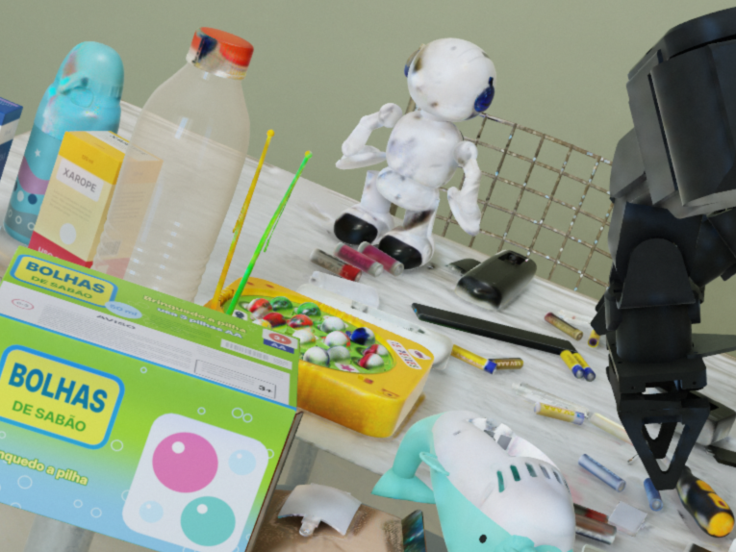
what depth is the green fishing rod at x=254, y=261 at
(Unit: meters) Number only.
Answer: 1.44
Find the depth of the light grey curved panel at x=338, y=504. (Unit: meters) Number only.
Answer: 1.25
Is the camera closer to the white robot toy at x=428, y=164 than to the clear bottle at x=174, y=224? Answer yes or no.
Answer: no
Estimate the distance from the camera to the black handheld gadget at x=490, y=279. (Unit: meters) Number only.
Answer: 1.86
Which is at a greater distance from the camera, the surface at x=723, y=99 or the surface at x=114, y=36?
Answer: surface at x=114, y=36
